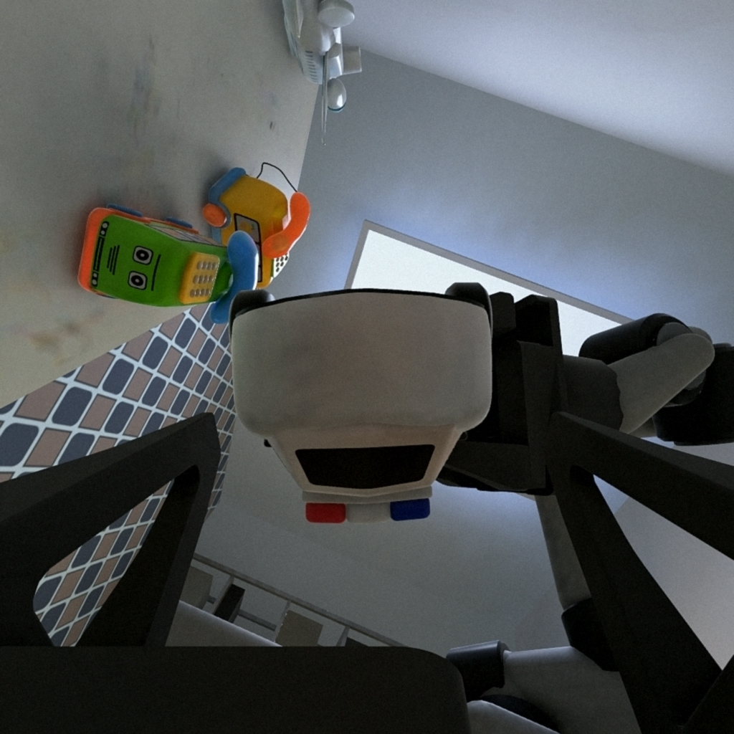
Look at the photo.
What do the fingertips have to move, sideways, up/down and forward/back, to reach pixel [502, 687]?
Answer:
126 mm to the right, 395 mm down, 127 mm forward
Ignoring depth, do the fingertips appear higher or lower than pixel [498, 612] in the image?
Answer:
higher
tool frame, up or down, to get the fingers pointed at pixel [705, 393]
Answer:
down
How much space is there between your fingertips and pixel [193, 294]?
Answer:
roughly 267 mm
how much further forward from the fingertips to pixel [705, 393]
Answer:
roughly 138 mm
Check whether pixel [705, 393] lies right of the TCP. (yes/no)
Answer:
yes
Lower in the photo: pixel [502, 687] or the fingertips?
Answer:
pixel [502, 687]
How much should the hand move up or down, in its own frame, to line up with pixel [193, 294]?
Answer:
34 mm down
